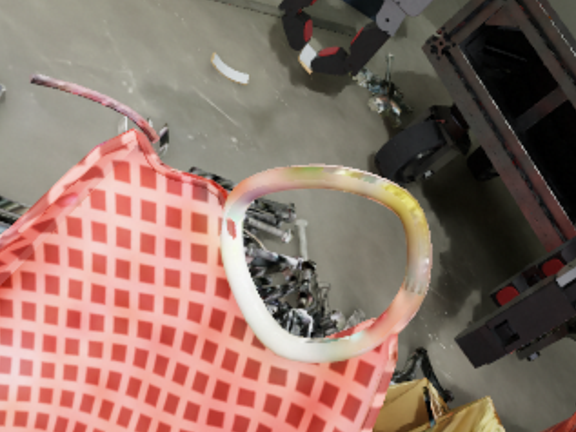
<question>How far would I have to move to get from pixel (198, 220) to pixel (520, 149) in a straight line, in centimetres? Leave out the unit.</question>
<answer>58.4</answer>
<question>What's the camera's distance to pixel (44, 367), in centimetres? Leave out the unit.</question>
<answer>41.7</answer>
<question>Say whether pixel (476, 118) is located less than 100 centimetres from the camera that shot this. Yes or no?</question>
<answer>yes</answer>
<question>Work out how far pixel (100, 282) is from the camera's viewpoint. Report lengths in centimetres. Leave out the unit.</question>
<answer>39.5</answer>
